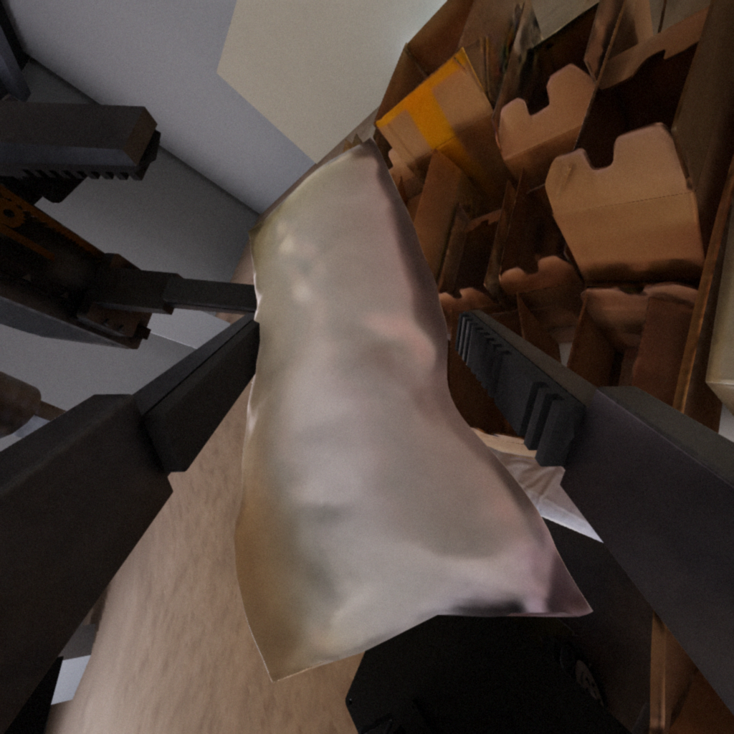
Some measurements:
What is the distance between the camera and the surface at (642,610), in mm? approximately 701 millimetres
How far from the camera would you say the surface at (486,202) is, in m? approximately 0.602 metres
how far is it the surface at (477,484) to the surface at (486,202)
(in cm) approximately 68.7 centimetres
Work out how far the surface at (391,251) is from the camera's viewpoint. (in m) approximately 0.079 metres
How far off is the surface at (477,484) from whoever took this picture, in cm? approximately 6.1 centimetres
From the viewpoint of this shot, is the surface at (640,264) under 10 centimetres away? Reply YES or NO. NO
